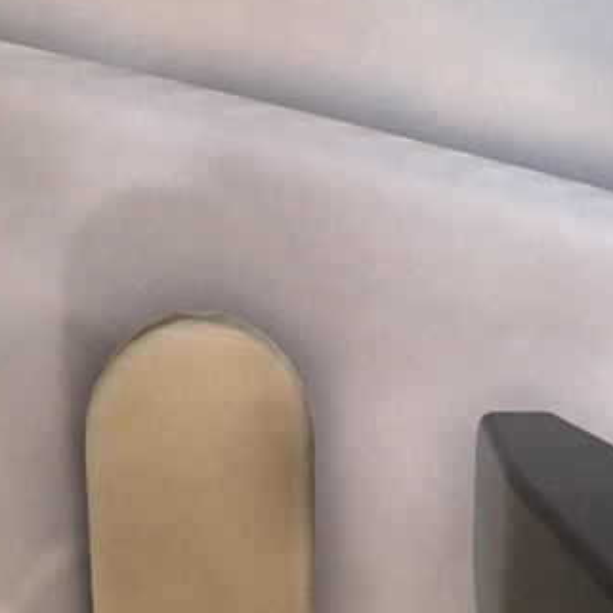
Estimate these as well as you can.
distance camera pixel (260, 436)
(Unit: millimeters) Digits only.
98
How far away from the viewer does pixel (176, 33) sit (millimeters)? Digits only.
112
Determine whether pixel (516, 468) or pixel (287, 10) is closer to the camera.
pixel (516, 468)
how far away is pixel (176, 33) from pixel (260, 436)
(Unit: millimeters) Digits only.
31
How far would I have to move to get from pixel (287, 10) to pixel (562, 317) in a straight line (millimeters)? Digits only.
28
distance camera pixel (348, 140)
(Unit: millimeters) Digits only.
107
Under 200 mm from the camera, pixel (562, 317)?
Yes.
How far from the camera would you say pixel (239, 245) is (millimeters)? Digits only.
108
